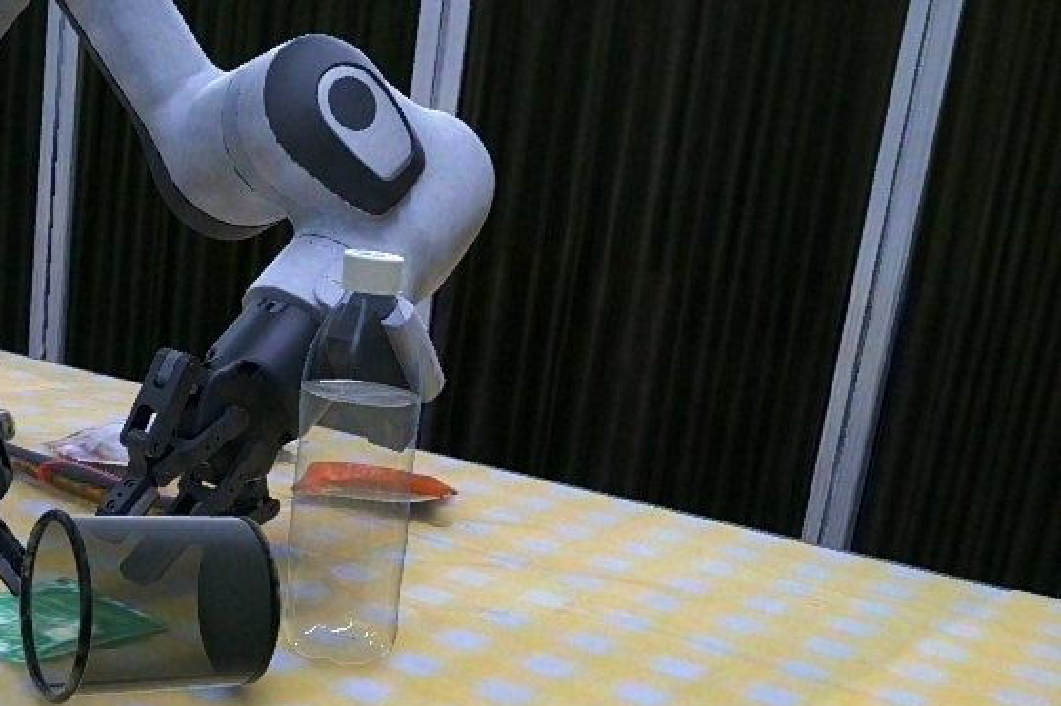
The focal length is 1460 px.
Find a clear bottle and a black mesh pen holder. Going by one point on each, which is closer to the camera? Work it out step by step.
Clear bottle: at (347, 587), depth ≈ 73.1 cm
Black mesh pen holder: at (122, 577), depth ≈ 63.6 cm
Comparison: 63.6 < 73.1
Answer: black mesh pen holder
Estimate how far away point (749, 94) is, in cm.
140.8
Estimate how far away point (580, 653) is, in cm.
81.3
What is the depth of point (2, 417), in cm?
111.8
